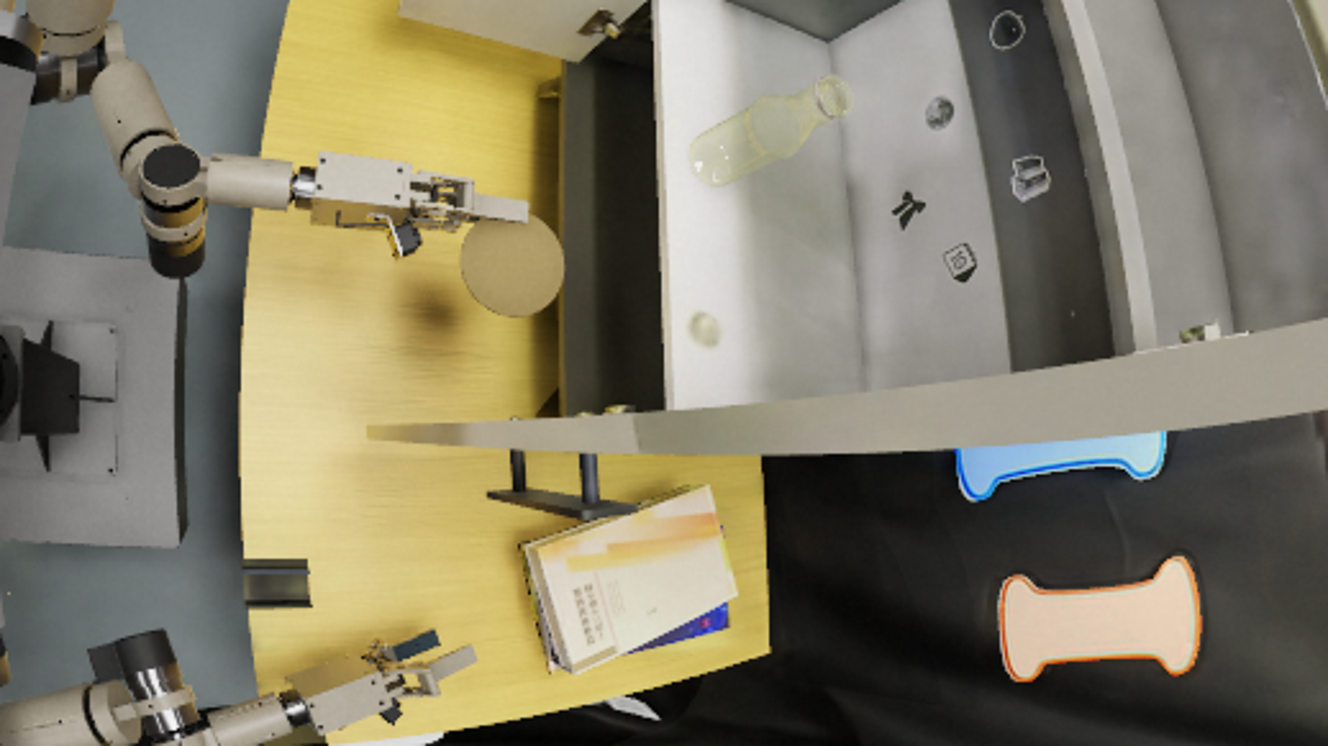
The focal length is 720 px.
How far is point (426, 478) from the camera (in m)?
0.80
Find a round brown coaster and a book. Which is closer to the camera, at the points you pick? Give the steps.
Round brown coaster: pixel (501, 278), depth ~ 62.6 cm
Book: pixel (649, 572), depth ~ 81.7 cm
Compare the depths: 62.6 < 81.7
Closer: round brown coaster
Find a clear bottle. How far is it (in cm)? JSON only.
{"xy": [734, 160], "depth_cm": 67.2}
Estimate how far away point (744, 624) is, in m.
1.01
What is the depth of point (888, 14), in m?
0.82
